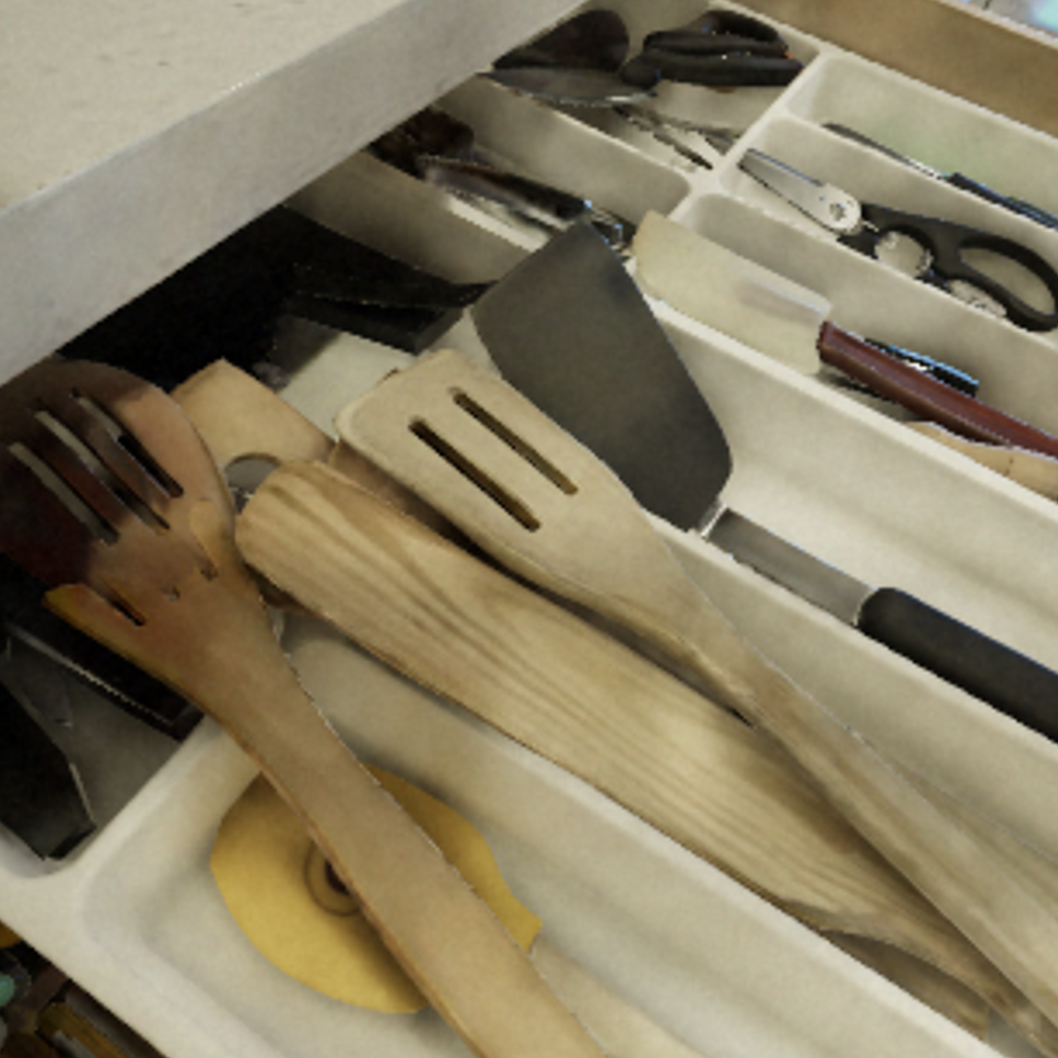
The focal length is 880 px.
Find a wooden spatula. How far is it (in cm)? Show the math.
Position in the image: (648, 731)
Opposite edges: (254, 494), (988, 958)
Apparent size = √((988 − 254)² + (958 − 494)²) = 868 px
Actual size ≈ 24.1 cm
Depth = focal length × actual size ÷ apparent size = 880 × 24.1 ÷ 868 = 24.4 cm
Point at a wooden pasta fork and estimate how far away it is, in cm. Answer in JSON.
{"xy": [413, 900], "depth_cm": 22.0}
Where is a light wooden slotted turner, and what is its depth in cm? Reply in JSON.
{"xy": [1049, 966], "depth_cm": 23.5}
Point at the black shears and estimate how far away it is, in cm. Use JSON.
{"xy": [745, 46], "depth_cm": 50.2}
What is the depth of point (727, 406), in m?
0.36
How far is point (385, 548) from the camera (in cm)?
24.7
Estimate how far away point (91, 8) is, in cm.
21.7
